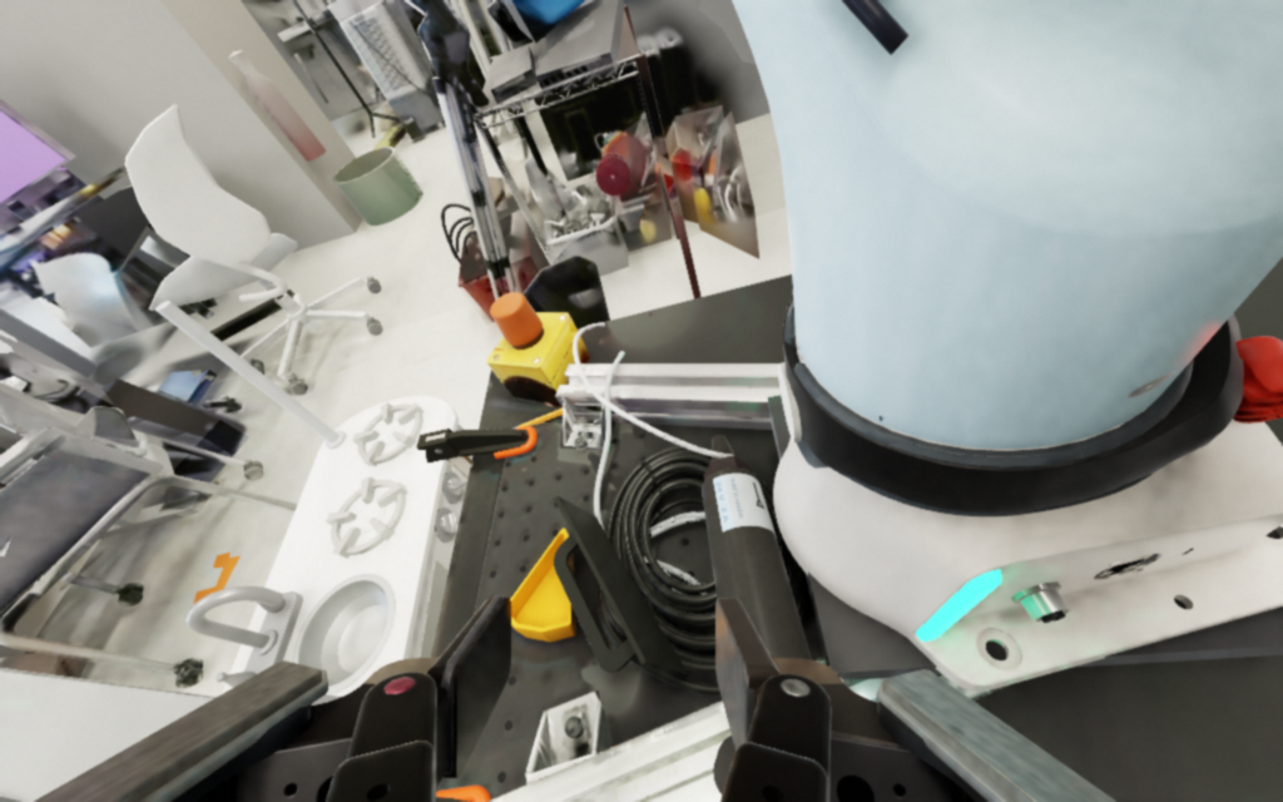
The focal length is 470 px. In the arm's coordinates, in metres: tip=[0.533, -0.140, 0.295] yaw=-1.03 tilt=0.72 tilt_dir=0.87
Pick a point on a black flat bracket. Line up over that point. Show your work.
Black flat bracket: pixel (648, 628)
Spot straight below the gripper: (718, 705)
Error right in the picture ≈ -0.031 m
Error up in the picture ≈ 0.035 m
Picture right, in the arm's axes = (cos(yaw), sin(yaw)) = (cos(-1.03), sin(-1.03)) = (0.515, -0.857)
Picture up, in the arm's axes = (-sin(yaw), cos(yaw)) = (0.857, 0.515)
Move = error right × picture right + error up × picture up = -0.031 × (0.515, -0.857) + 0.035 × (0.857, 0.515) = (0.014, 0.045) m
Goal = tip + move = (0.533, -0.140) + (0.014, 0.045) = (0.547, -0.095) m
Length of the move = √(0.014² + 0.045²) = 0.047 m
Lined up already (within 0.02 m)? 0.047 ≥ 0.02, so no
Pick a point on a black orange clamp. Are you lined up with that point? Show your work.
Black orange clamp: pixel (496, 441)
Spot straight below the gripper: (718, 705)
Error right in the picture ≈ -0.182 m
Error up in the picture ≈ 0.211 m
Picture right, in the arm's axes = (cos(yaw), sin(yaw)) = (cos(-1.03), sin(-1.03)) = (0.515, -0.857)
Picture up, in the arm's axes = (-sin(yaw), cos(yaw)) = (0.857, 0.515)
Move = error right × picture right + error up × picture up = -0.182 × (0.515, -0.857) + 0.211 × (0.857, 0.515) = (0.087, 0.265) m
Goal = tip + move = (0.533, -0.140) + (0.087, 0.265) = (0.620, 0.125) m
Length of the move = √(0.087² + 0.265²) = 0.279 m
Lined up (within 0.02 m)? 0.279 ≥ 0.02, so no
